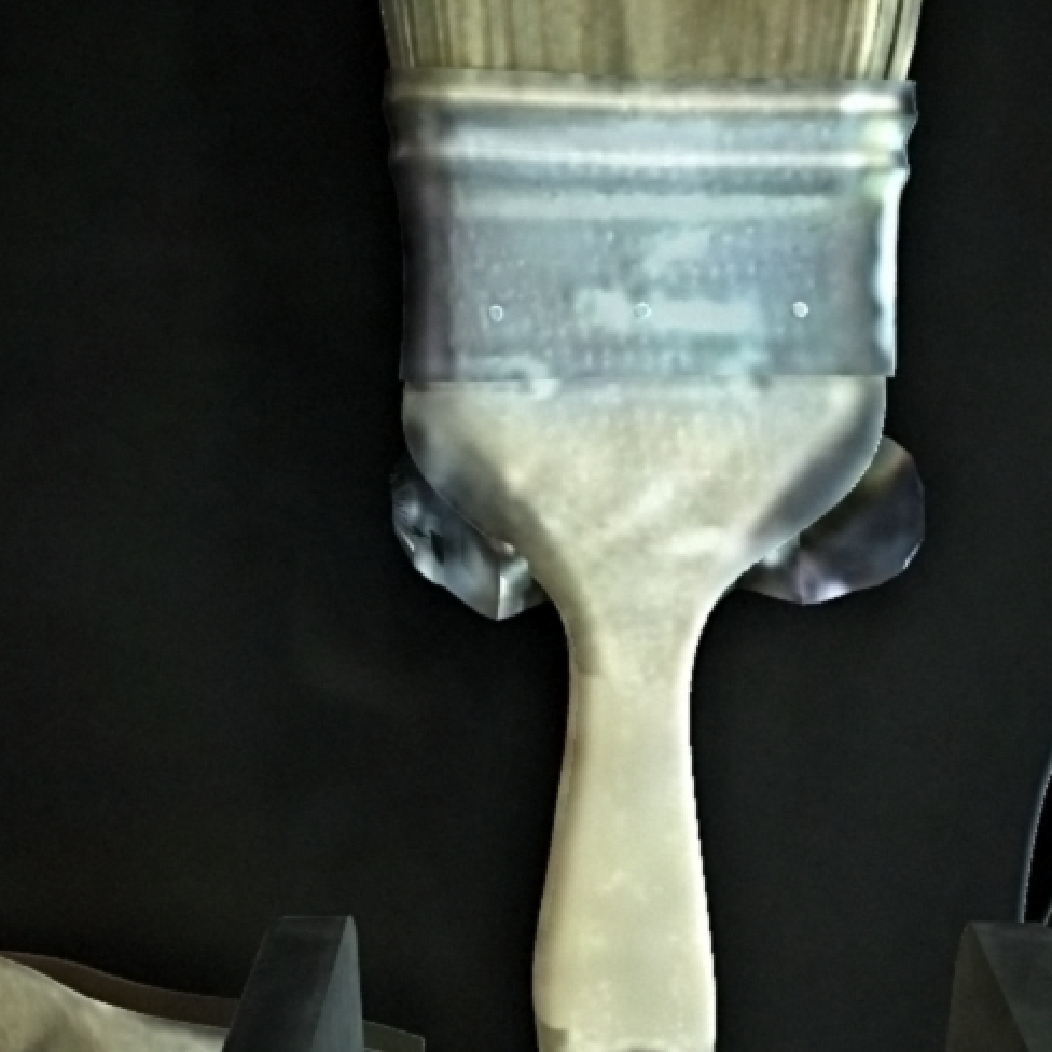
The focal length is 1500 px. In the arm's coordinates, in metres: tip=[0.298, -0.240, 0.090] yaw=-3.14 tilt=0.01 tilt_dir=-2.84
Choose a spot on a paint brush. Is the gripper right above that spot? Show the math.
Paint brush: at (626, 378)
Where the gripper would land: (626, 761)
Error right in the picture ≈ -0.001 m
Error up in the picture ≈ 0.048 m
Picture right, in the arm's axes = (cos(yaw), sin(yaw)) = (cos(-3.14), sin(-3.14)) = (-1.000, -0.002)
Picture up, in the arm's axes = (-sin(yaw), cos(yaw)) = (0.002, -1.000)
Move = error right × picture right + error up × picture up = -0.001 × (-1.000, -0.002) + 0.048 × (0.002, -1.000) = (0.001, -0.048) m
Target = tip + move = (0.298, -0.240) + (0.001, -0.048) = (0.299, -0.288) m
Distance to move = √(0.001² + (-0.048)²) = 0.048 m
Lined up (within 0.02 m)? 0.048 ≥ 0.02, so no
